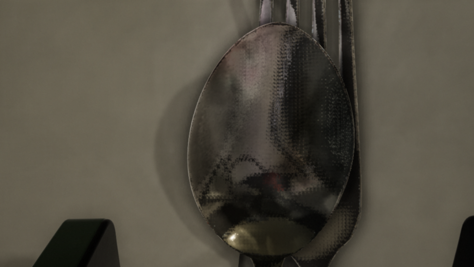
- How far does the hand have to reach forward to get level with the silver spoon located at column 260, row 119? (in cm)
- I'd say 3.0 cm.
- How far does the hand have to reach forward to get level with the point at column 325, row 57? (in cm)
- I'd say 2.3 cm.
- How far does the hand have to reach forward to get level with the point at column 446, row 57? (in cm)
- I'd say 4.3 cm.
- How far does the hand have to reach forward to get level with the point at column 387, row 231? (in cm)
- I'd say 3.5 cm.
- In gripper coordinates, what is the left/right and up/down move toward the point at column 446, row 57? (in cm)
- The in-plane displacement from the gripper axis to the point at column 446, row 57 amounts to 4.3 cm to the right and 2.4 cm up.
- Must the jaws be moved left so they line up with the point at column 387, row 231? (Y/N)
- N
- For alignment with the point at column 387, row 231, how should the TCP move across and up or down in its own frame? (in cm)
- The alignment correction needed for the point at column 387, row 231 in the end effector's frame is 3.2 cm to the right and 2.1 cm down.
